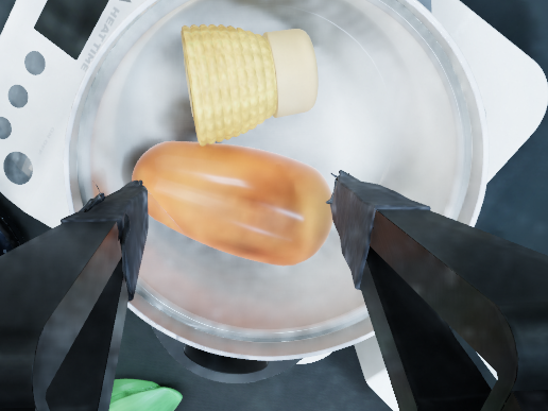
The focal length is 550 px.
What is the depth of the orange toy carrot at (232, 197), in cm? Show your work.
Actual span ≈ 3.5 cm
Opposite edges: (219, 250), (245, 146)
Apparent span = √((245 − 219)² + (250 − 146)²) = 107 px
Distance from the camera = focal length × actual span / apparent span = 550 × 3.5 / 107 = 18.0 cm
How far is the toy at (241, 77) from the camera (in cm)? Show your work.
Actual span ≈ 3.9 cm
Opposite edges: (188, 86), (317, 65)
Apparent span = √((317 − 188)² + (86 − 65)²) = 131 px
Distance from the camera = focal length × actual span / apparent span = 550 × 3.9 / 131 = 16.4 cm
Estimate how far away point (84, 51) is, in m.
0.197
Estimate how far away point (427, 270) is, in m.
0.097
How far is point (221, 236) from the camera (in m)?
0.177
